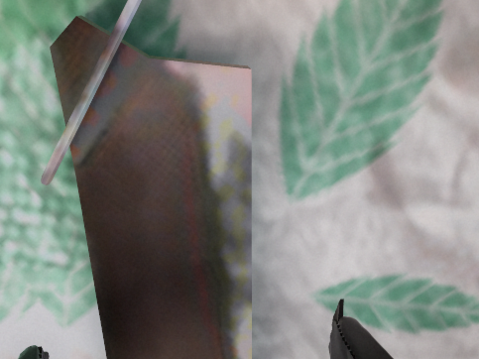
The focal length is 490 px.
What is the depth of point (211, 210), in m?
0.10
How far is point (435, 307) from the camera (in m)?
0.11
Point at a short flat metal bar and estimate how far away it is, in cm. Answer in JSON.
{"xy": [163, 128], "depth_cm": 9.4}
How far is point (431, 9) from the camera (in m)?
0.10
